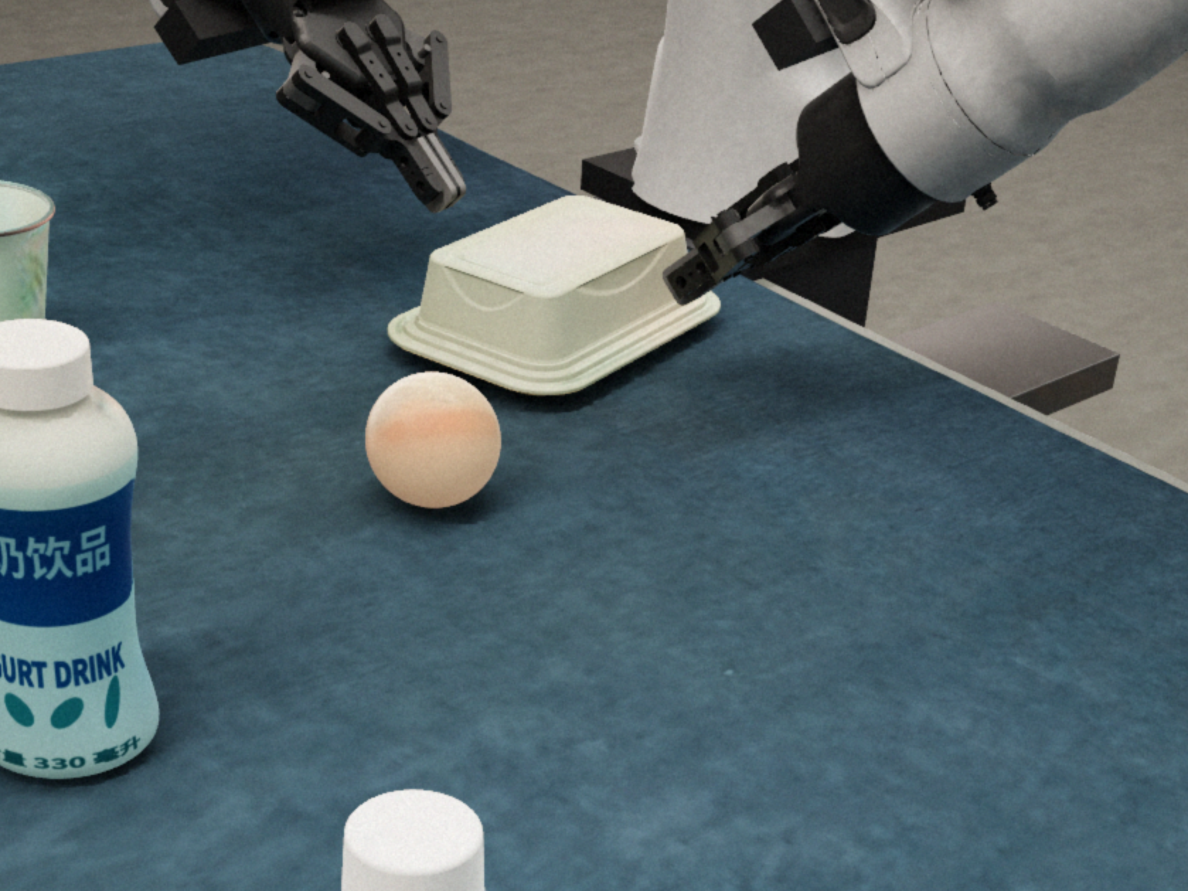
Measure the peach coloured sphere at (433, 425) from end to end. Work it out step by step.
Physical size ≈ 6.3 cm
Edge pixels: (433, 372), (433, 508)
Size in pixels = 508 - 372 = 136 px
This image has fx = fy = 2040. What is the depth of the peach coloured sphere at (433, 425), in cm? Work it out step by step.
Depth = focal length × physical size / size in pixels = 2040 × 6.3 / 136 = 94.5 cm
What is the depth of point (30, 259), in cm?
103.5
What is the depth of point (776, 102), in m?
1.267
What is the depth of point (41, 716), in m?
0.762
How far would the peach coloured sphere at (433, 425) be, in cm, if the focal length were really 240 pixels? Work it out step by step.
Depth = focal length × physical size / size in pixels = 240 × 6.3 / 136 = 11.1 cm
